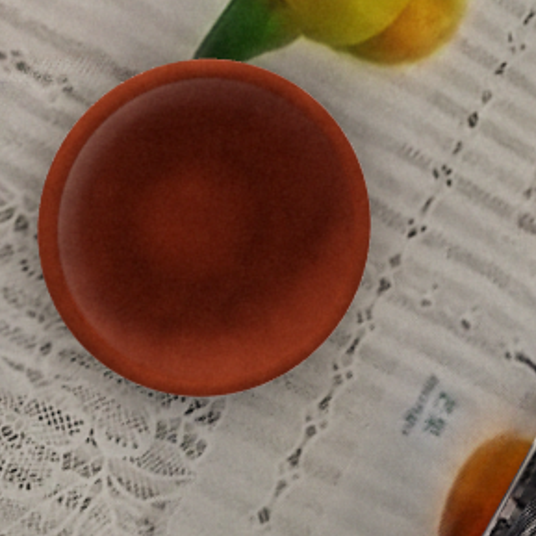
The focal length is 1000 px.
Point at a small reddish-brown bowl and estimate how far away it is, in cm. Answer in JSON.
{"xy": [154, 216], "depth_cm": 24.5}
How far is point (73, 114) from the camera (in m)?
0.244
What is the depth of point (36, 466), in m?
0.245
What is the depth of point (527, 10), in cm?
26.8
